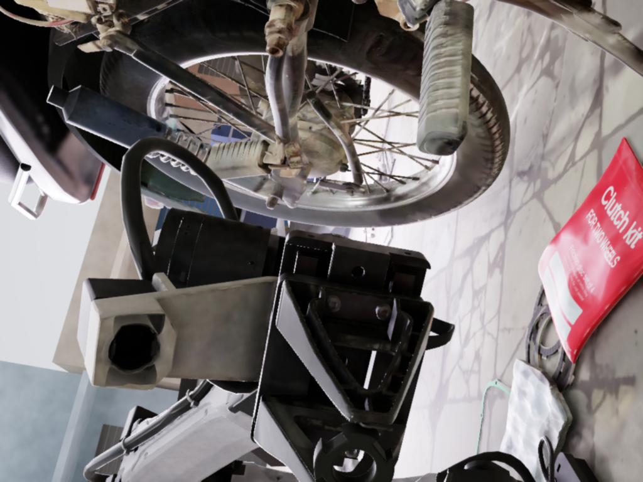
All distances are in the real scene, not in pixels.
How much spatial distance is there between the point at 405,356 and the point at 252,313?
8.2 centimetres

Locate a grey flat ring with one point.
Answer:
(543, 325)

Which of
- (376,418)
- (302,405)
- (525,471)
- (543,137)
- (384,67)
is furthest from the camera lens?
(543,137)

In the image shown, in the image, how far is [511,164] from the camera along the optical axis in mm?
1066

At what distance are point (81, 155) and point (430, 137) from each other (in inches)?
34.71

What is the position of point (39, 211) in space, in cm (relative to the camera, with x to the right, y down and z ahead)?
(-57.2, -6.1, 130.3)

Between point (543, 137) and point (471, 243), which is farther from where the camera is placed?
point (471, 243)

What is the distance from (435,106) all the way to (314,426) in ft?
0.76

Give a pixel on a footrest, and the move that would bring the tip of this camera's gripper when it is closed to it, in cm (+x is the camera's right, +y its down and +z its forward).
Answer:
(449,23), offset (9.0, -18.7, 32.9)

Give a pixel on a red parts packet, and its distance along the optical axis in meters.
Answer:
(579,297), 0.689 meters

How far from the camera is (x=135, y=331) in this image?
0.27 metres

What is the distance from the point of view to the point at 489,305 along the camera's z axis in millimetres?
1043

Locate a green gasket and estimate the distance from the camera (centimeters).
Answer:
(508, 390), 89.4 centimeters

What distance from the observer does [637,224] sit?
61.8 cm

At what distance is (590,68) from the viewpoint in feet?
2.73

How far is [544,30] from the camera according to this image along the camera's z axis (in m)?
1.03

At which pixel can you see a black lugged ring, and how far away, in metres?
(345,440), 0.198 metres

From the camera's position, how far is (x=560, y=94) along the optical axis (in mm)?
914

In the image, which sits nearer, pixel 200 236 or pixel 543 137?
pixel 200 236

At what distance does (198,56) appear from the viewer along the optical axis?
31.57 inches

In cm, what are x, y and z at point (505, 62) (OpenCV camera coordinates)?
(34.6, -33.7, 121.0)

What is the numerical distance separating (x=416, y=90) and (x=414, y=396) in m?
0.82
